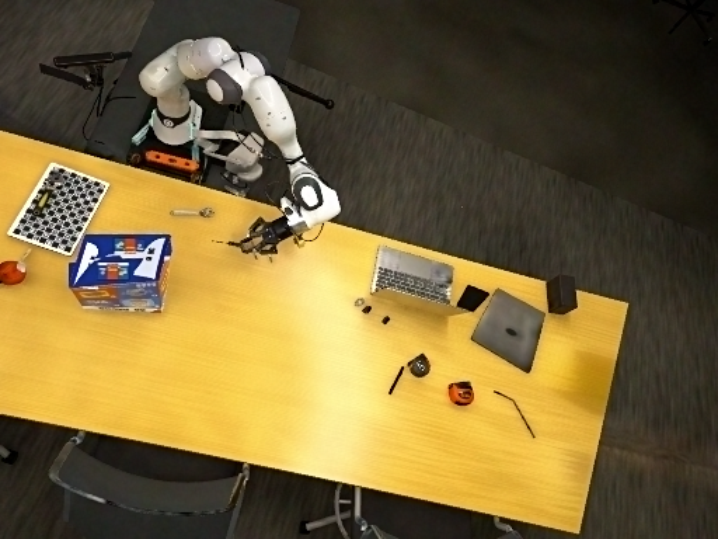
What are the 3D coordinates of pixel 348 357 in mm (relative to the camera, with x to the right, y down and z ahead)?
(-36, 301, 2024)

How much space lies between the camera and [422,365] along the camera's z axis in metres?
2.047

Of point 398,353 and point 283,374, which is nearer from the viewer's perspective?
point 283,374

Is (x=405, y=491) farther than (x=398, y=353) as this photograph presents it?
No

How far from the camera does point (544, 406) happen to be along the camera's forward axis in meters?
2.151

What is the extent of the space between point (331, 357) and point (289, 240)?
0.458 metres

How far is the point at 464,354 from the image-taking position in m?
2.151

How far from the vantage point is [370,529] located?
6.066ft

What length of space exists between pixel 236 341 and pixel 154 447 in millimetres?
457

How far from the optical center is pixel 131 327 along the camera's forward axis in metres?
1.866

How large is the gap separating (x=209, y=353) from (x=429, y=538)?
1051mm

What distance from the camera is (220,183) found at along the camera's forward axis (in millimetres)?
2295

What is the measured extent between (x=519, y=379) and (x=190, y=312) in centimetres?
120.0

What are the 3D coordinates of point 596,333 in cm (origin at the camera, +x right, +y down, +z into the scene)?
(95.0, 25.5, 235.4)

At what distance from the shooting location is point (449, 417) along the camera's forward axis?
79.97 inches

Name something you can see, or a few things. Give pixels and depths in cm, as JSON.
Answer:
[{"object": "black box", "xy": [557, 287], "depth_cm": 229.2}, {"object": "snack box", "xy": [129, 261], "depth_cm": 171.2}, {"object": "closed laptop", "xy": [513, 341], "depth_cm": 221.5}]

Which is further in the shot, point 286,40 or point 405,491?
point 286,40

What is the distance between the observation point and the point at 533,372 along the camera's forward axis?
7.212 feet
